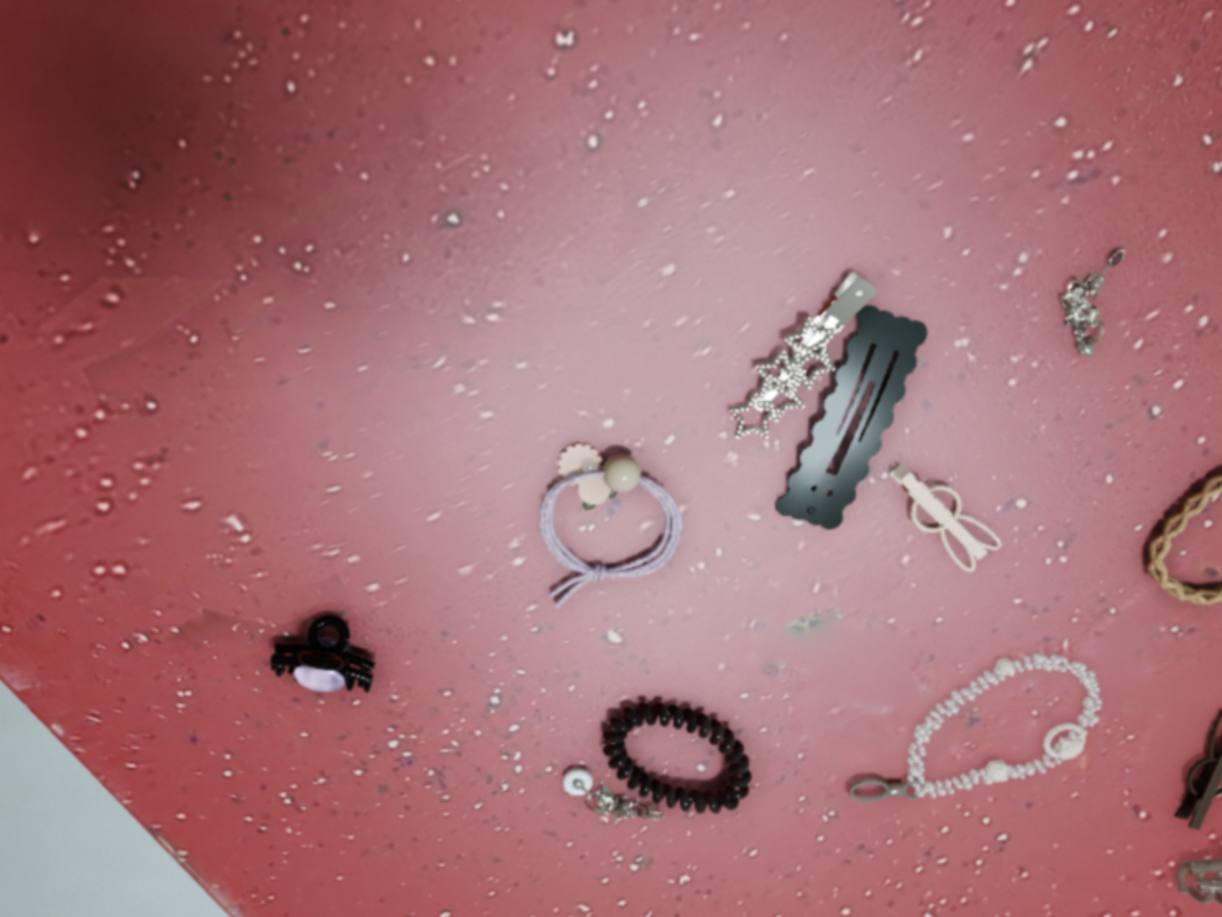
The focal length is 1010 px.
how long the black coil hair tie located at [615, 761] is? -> It's about 65mm long.
